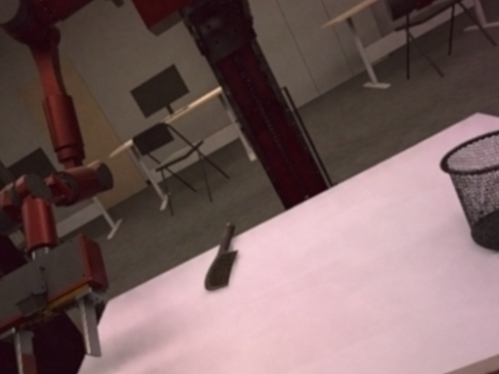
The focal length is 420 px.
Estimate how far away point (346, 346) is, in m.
0.435
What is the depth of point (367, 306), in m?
0.469
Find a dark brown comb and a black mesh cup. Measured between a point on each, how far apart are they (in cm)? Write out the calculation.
Dark brown comb: at (219, 271), depth ≈ 73.7 cm
Black mesh cup: at (494, 243), depth ≈ 44.5 cm
Offset across the image ≈ 27.8 cm
Depth offset = 73.7 − 44.5 = 29.2 cm
Straight-line distance = √(offset across the image² + depth offset²) = √(27.8² + 29.2²) = 40.3 cm
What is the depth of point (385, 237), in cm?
57.1
